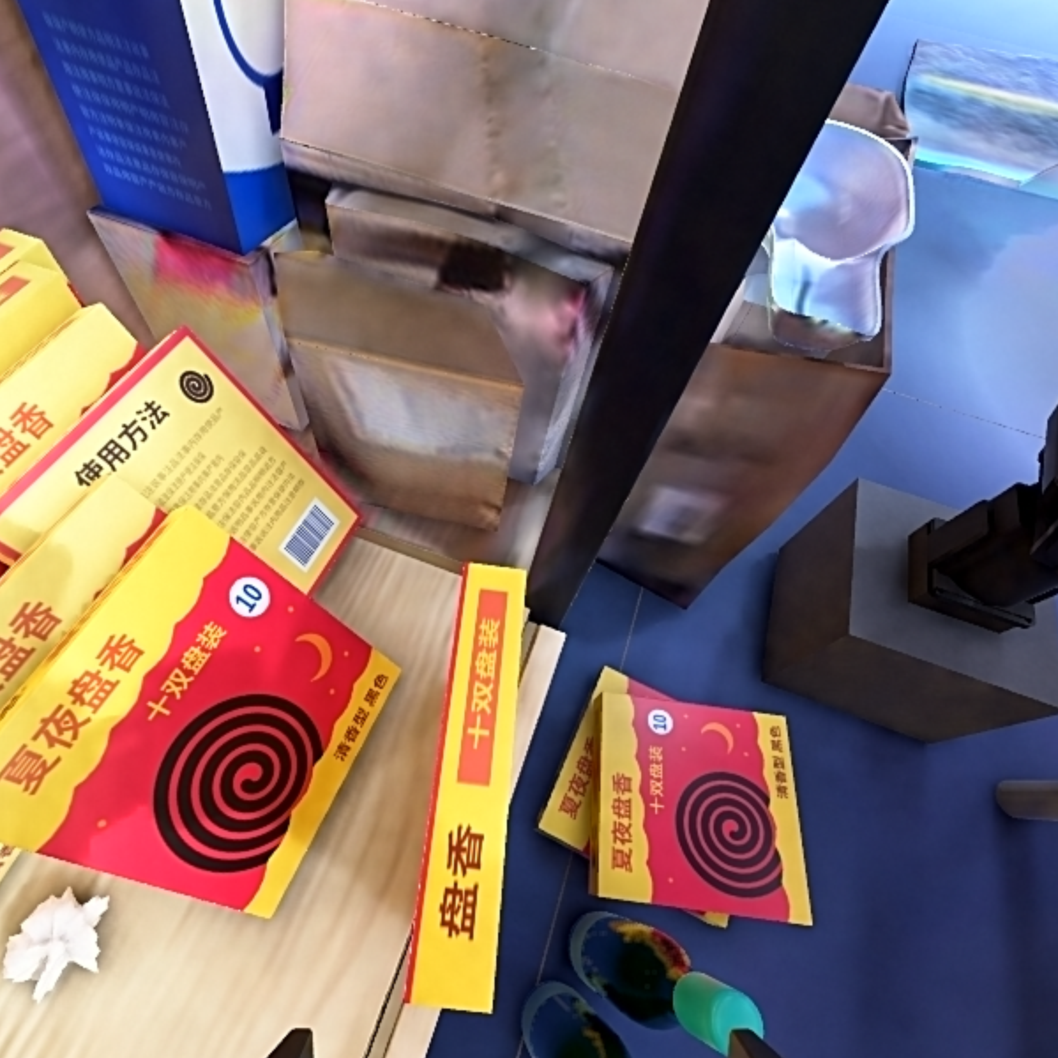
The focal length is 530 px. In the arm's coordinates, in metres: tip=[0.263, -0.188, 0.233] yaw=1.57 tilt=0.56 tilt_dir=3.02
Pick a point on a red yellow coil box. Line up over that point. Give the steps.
Red yellow coil box: at (474, 686)
Where the gripper would land: (463, 917)
Offset right in the picture ≈ -0.008 m, ignoring height (the point only appears right of the landing spot because of the viewpoint)
Offset up in the picture ≈ 0.087 m
Picture right, in the arm's axes = (cos(yaw), sin(yaw)) = (cos(1.57), sin(1.57)) = (0.001, 1.000)
Picture up, in the arm's axes = (-sin(yaw), cos(yaw)) = (-1.000, 0.001)
Move = offset right × picture right + offset up × picture up = -0.008 × (0.001, 1.000) + 0.087 × (-1.000, 0.001) = (-0.087, -0.008) m
Goal = tip + move = (0.263, -0.188) + (-0.087, -0.008) = (0.176, -0.196) m
Distance to move = √((-0.087)² + (-0.008)²) = 0.087 m
Already lined up (within 0.02 m)? 0.087 ≥ 0.02, so no
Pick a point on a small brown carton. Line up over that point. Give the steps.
Small brown carton: at (414, 401)
Where the gripper would land: (463, 917)
Offset right in the picture ≈ -0.036 m
Offset up in the picture ≈ 0.246 m
Picture right, in the arm's axes = (cos(yaw), sin(yaw)) = (cos(1.57), sin(1.57)) = (0.001, 1.000)
Picture up, in the arm's axes = (-sin(yaw), cos(yaw)) = (-1.000, 0.001)
Move = offset right × picture right + offset up × picture up = -0.036 × (0.001, 1.000) + 0.246 × (-1.000, 0.001) = (-0.246, -0.036) m
Goal = tip + move = (0.263, -0.188) + (-0.246, -0.036) = (0.017, -0.224) m
Distance to move = √((-0.246)² + (-0.036)²) = 0.249 m
Already lined up (within 0.02 m)? 0.249 ≥ 0.02, so no
